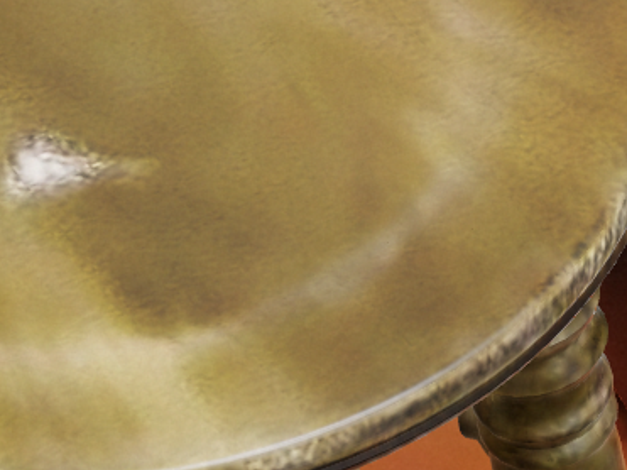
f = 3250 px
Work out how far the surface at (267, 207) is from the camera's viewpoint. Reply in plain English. The camera is 34.7 inches from the surface at (267, 207).
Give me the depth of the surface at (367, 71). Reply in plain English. Looks like 36.2 inches.
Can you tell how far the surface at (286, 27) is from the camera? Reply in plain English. Maybe 36.7 inches.
